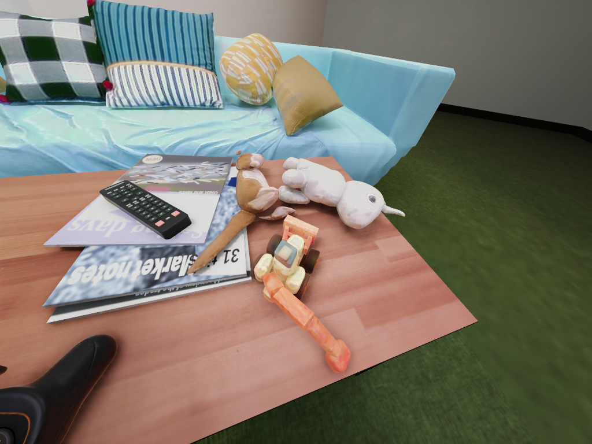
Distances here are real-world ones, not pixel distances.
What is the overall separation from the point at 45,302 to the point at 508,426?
40.48 inches

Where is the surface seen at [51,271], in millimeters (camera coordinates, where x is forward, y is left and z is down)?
(219, 311, 63)

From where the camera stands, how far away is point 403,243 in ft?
0.98

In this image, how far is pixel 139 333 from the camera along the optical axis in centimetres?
18.3

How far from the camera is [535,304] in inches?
28.68

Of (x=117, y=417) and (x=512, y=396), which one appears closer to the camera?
(x=117, y=417)

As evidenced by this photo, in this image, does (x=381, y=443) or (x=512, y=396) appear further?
(x=512, y=396)

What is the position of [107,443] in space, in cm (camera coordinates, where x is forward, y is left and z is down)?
(13.4, 14.7, 17.3)

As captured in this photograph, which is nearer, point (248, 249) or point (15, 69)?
point (248, 249)

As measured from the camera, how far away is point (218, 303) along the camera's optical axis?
0.685 feet

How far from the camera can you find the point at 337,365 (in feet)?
0.53

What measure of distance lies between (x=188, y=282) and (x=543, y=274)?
148.8 cm

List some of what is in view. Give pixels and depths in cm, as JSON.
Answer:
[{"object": "blue striped pillow", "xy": [173, 46], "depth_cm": 70.5}, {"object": "white plush unicorn", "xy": [325, 185], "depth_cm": 29.1}, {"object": "toy excavator", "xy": [288, 279], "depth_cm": 19.2}, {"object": "magazine", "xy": [121, 304], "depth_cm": 19.4}]

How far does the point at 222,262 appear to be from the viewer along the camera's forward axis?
234 millimetres

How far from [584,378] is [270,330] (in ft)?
3.67

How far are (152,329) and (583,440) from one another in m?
1.10

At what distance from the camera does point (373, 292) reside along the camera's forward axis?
234mm

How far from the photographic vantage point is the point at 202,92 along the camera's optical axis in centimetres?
74.9
